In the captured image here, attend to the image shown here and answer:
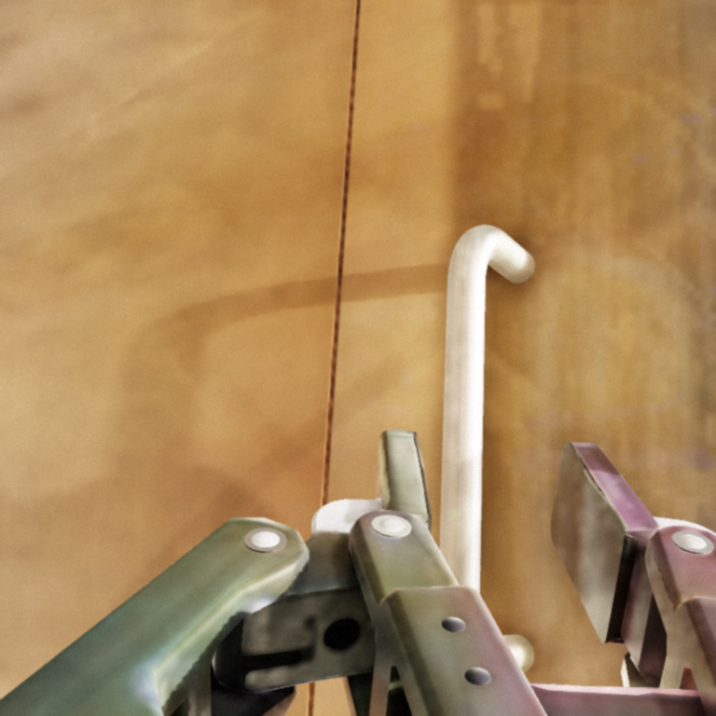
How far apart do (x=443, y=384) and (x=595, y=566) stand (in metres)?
0.09

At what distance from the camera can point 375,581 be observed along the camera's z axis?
10.9cm

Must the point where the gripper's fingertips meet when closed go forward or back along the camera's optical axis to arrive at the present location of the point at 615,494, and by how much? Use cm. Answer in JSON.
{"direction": "back", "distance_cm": 2.6}

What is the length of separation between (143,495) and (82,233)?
119 mm

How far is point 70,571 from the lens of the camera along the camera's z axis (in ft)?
0.96

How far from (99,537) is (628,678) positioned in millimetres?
208

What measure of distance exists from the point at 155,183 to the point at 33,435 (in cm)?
10.9

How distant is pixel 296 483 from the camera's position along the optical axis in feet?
0.81

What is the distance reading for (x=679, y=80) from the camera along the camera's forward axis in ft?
0.68

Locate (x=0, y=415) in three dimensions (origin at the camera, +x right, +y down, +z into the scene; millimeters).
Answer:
(-146, 23, 340)

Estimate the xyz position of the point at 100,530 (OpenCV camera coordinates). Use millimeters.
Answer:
(-89, 60, 289)

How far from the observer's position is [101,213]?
334 millimetres

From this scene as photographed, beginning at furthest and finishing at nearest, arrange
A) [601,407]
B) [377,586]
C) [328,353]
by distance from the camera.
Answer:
[328,353] → [601,407] → [377,586]

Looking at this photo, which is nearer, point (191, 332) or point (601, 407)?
point (601, 407)

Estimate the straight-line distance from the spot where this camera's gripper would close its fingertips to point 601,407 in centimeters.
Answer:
4.6

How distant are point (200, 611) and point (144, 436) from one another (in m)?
0.20

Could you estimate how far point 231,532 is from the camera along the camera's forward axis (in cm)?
11.7

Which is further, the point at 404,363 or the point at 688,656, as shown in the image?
the point at 404,363

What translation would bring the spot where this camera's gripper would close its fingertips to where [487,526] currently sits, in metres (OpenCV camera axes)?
(0.006, 0.017, 0.039)

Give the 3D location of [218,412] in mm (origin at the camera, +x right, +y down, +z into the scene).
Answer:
(-45, 18, 271)

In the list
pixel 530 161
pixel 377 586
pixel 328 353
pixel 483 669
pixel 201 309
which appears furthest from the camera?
pixel 201 309

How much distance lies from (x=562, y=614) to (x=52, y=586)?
0.19 m

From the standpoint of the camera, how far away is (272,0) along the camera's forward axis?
1.003 feet

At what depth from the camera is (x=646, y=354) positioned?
19.6 cm

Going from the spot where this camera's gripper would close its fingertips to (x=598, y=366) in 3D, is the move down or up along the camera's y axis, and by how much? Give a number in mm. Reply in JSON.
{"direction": "up", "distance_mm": 23}

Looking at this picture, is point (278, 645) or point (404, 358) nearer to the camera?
point (278, 645)

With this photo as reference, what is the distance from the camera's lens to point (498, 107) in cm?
23.7
